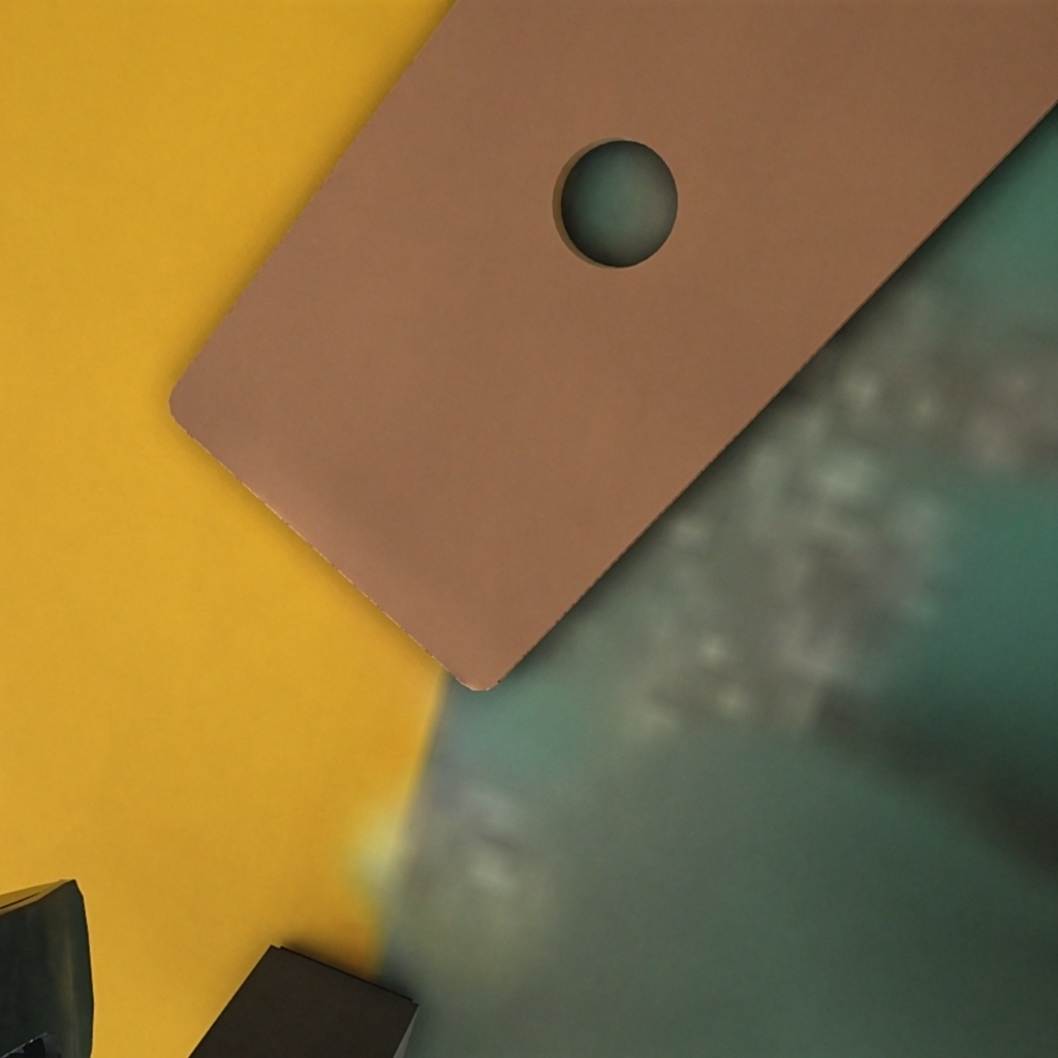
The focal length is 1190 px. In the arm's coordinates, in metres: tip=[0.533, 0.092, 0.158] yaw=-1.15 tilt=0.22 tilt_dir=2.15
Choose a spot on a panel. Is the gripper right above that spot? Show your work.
Panel: pixel (566, 382)
Spot straight below the gripper: (739, 482)
Error right in the image ≈ -0.036 m
Error up in the image ≈ 0.022 m
Image right, in the arm's axes = (cos(yaw), sin(yaw)) = (cos(-1.15), sin(-1.15)) = (0.408, -0.913)
Image up, in the arm's axes = (-sin(yaw), cos(yaw)) = (0.913, 0.408)
Move = error right × image right + error up × image up = -0.036 × (0.408, -0.913) + 0.022 × (0.913, 0.408) = (0.005, 0.042) m
Goal = tip + move = (0.533, 0.092) + (0.005, 0.042) = (0.538, 0.134) m
Distance to move = √(0.005² + 0.042²) = 0.042 m
Lined up (within 0.02 m)? 0.042 ≥ 0.02, so no
